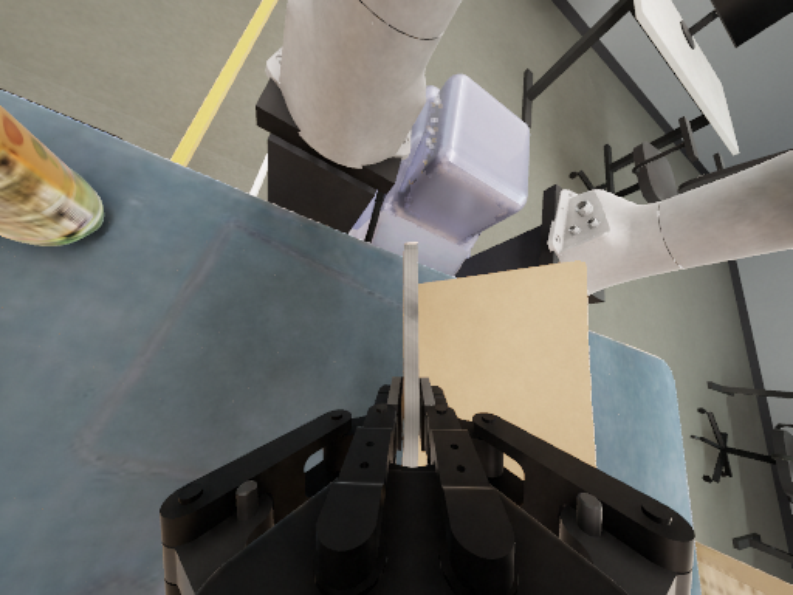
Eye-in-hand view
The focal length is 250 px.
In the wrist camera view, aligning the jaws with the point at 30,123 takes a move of 313 mm to the left and 197 mm up.
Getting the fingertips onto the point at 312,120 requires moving 106 mm to the left, 240 mm up and 136 mm forward.
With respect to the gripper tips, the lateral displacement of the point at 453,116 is 69 mm to the right.
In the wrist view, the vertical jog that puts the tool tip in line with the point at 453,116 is 333 mm up.
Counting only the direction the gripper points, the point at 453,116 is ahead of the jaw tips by 290 mm.
